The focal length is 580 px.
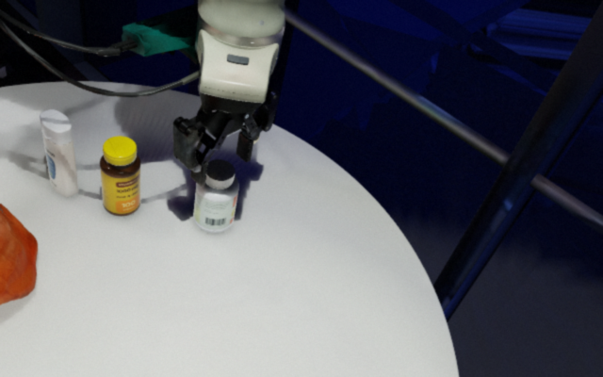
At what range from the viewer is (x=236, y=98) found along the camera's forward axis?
1.811ft

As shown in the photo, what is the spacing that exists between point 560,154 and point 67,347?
3.614 ft

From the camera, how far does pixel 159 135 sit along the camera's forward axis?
2.965 feet

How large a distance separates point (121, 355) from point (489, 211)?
0.923 meters

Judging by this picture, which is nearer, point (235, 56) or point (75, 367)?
point (235, 56)

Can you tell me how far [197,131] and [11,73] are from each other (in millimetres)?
677

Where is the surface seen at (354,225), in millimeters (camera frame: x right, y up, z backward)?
(78, -55, -851)

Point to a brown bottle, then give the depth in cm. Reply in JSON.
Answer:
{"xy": [118, 178], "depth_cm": 72.5}

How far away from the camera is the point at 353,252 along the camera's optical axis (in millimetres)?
816

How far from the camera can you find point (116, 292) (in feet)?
2.294

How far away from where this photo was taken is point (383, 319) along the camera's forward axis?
74.8 centimetres

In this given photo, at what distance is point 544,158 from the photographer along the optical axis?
3.833 feet

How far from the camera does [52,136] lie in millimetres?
709

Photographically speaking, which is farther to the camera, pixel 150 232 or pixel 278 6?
pixel 150 232

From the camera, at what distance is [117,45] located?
0.595 metres

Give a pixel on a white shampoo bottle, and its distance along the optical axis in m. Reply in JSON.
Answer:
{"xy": [64, 158], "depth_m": 0.733}

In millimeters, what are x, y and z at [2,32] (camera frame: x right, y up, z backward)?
(-632, 329, -1223)

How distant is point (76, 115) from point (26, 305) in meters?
0.342

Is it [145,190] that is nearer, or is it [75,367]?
[75,367]
